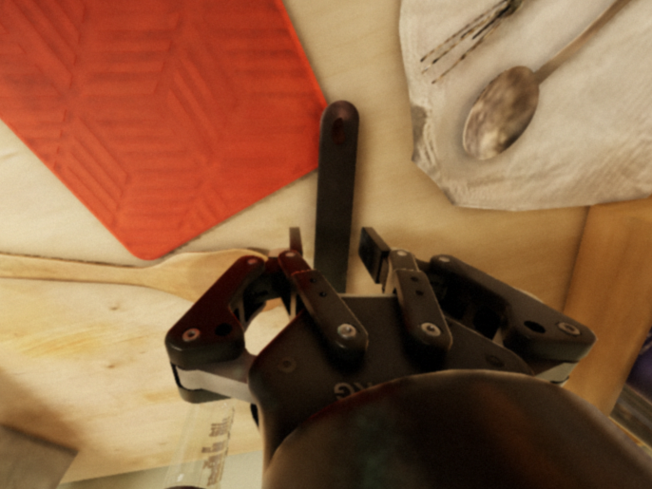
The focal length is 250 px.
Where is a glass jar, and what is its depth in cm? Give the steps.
Position in the image: (192, 460)
Edges: (178, 440), (227, 449)
Apparent span = sqrt((227 - 178)**2 + (449 - 440)**2) = 50 px
Physical span ~ 4.6 cm
Depth = focal length * physical span / apparent span = 250 * 4.6 / 50 = 23.0 cm
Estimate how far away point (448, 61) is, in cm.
14.5
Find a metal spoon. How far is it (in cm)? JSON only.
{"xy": [489, 112], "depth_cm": 15.7}
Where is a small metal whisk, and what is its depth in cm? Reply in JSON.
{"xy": [514, 1], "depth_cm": 13.3}
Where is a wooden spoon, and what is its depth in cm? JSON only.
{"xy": [181, 269], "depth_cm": 20.6}
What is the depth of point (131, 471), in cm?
37.1
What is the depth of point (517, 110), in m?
0.16
